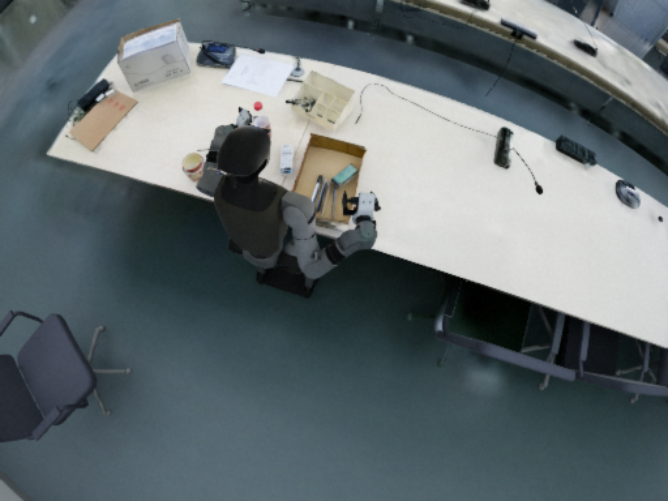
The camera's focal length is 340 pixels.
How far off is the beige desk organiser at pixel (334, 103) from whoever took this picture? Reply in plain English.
Estimated at 1.31 m.

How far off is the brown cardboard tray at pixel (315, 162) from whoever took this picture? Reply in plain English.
Estimated at 1.29 m.

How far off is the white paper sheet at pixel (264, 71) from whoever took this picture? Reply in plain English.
Estimated at 1.41 m.

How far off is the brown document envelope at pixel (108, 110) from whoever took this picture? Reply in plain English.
Estimated at 1.33 m.

